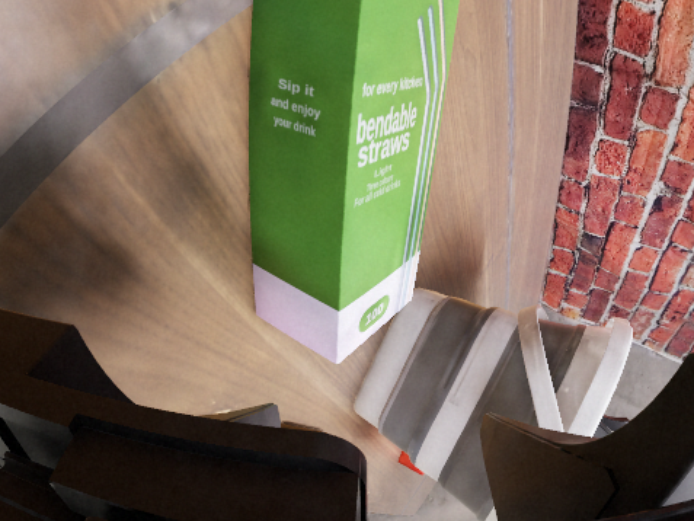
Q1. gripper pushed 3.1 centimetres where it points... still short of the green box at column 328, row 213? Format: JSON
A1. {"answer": true}

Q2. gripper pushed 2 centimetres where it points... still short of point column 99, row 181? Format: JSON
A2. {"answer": true}

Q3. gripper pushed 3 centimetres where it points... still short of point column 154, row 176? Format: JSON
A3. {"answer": true}

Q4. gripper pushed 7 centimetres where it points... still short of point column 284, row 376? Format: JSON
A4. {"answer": true}

